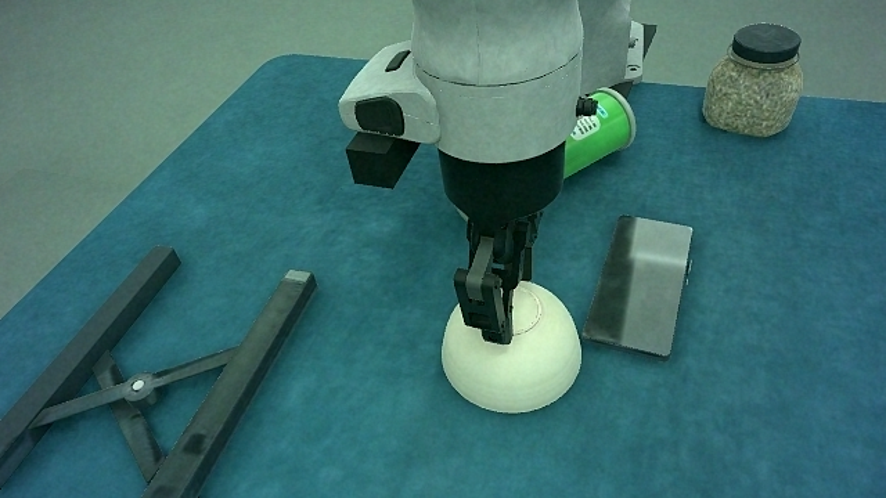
1. How much is the width of the black smartphone?
[1] 5 centimetres [2] 7 centimetres [3] 4 centimetres [4] 10 centimetres
[2] 7 centimetres
2. Estimate the camera's range to the jar at (749, 100).
[1] 46 centimetres [2] 65 centimetres [3] 91 centimetres [4] 127 centimetres
[2] 65 centimetres
